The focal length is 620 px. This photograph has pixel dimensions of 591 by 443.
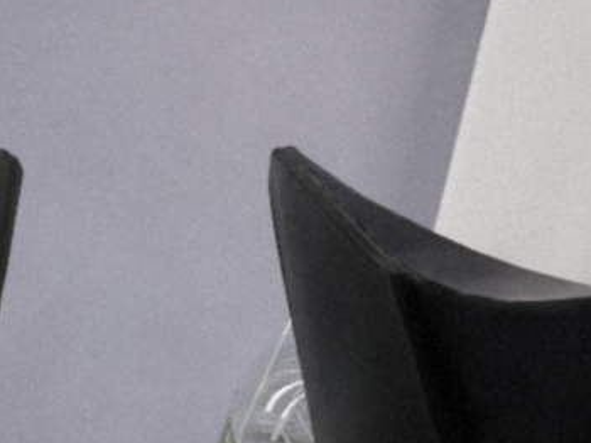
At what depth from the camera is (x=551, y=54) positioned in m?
0.425

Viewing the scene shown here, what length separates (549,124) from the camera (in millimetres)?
424

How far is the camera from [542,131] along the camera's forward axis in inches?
16.94

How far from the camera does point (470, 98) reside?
51.8cm

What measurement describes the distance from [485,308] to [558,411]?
11mm

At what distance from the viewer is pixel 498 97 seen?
47.9 centimetres

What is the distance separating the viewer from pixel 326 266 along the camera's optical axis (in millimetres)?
104

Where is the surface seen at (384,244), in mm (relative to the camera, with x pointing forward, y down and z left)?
(88, 2, -11)

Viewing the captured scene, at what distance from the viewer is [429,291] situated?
0.074m

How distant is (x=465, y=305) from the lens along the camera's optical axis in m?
0.067

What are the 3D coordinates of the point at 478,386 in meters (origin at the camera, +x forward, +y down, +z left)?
(0.067, 0.015, -0.016)

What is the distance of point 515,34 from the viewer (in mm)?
463

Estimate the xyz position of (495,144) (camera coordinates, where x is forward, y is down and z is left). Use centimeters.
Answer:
(48.1, -5.8, -13.5)
